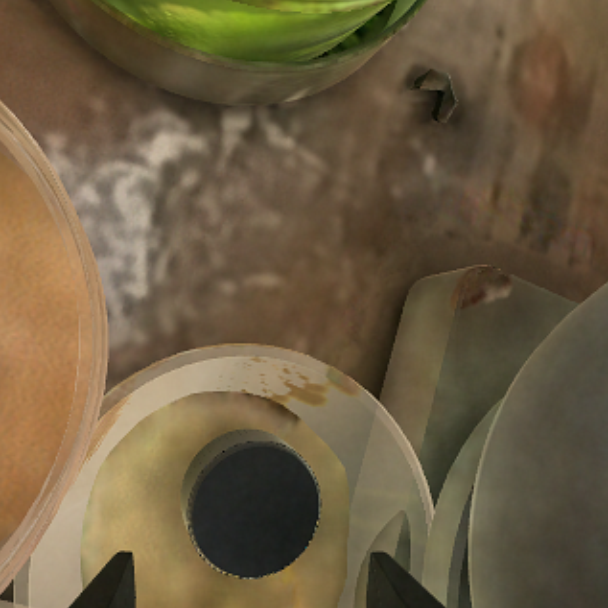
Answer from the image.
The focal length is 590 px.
### What's the remaining forward stroke to the dark bottle cap, in inches? Digits only.
1.5

### Is the gripper pointing at the dark bottle cap tightly enough, meaning within 2 inches? Reply YES or NO.
YES

